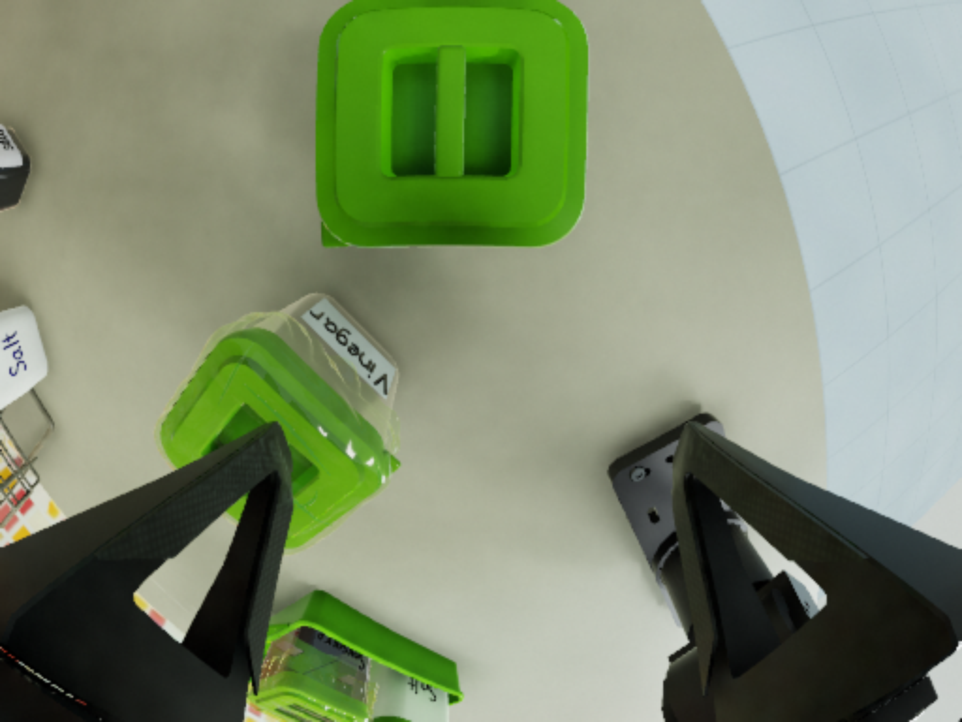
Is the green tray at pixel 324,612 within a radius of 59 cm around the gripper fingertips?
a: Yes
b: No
a
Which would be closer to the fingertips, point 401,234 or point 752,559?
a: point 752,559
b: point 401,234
b
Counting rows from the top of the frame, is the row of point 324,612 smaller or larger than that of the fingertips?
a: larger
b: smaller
a
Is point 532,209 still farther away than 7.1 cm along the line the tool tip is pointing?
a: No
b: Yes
a
